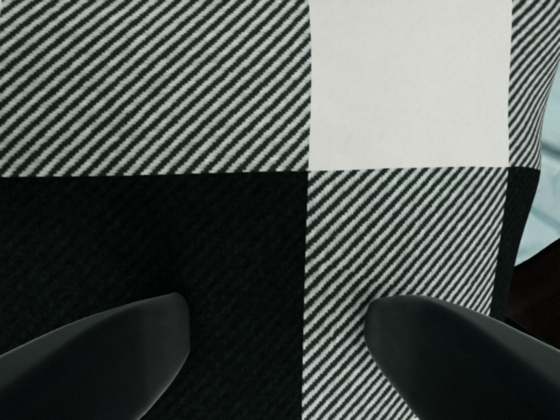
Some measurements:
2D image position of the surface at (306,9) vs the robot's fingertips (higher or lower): higher
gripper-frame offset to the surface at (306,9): right: 0.008m; up: 0.094m; forward: 0.007m
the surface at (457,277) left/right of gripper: right
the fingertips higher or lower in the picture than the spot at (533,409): higher
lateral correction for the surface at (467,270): right
